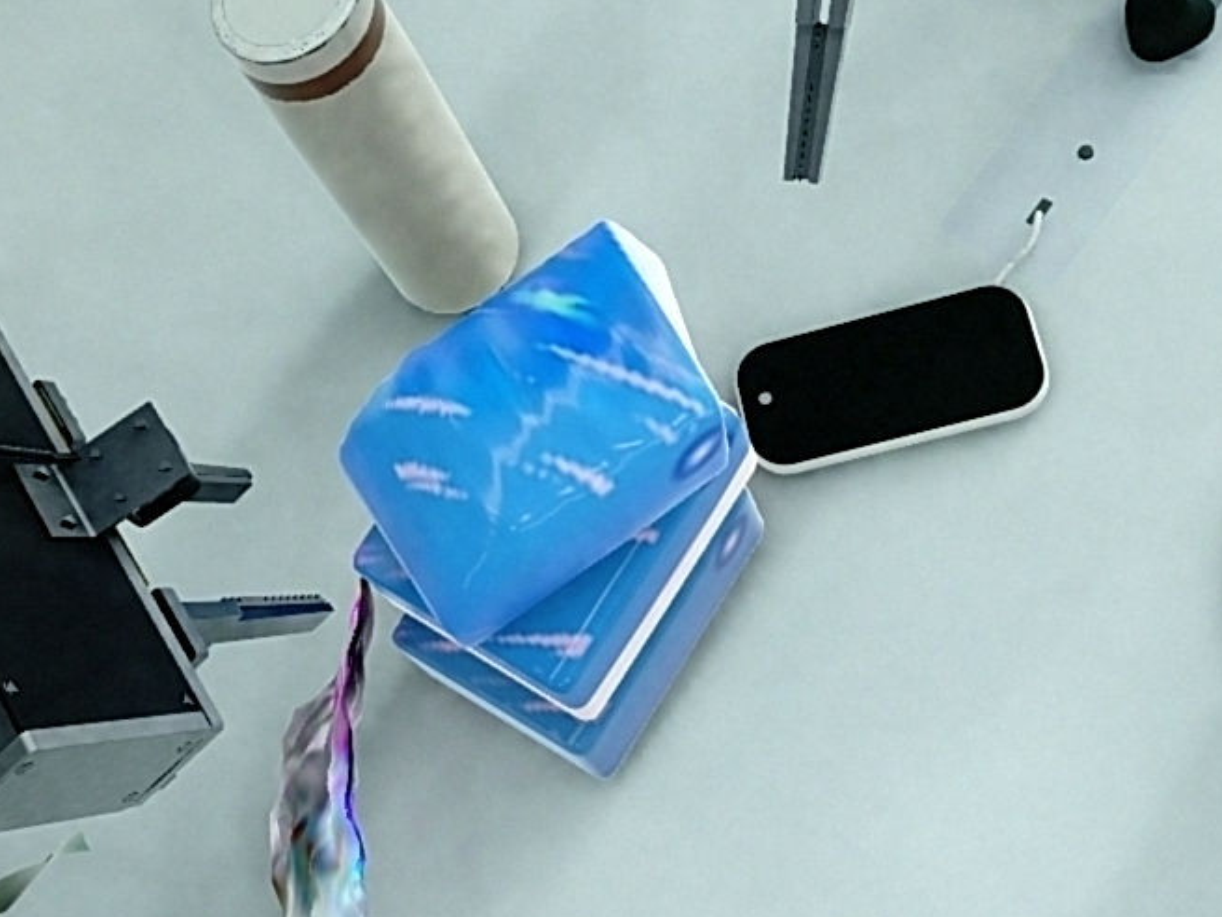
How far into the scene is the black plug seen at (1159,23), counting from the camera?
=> The black plug seen at (1159,23) sits about 822 mm away.
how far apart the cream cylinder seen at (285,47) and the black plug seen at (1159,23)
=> About 388 mm.
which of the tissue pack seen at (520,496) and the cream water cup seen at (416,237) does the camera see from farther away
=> The farther one is the cream water cup.
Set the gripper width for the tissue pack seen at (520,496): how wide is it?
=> I'd say 135 mm.
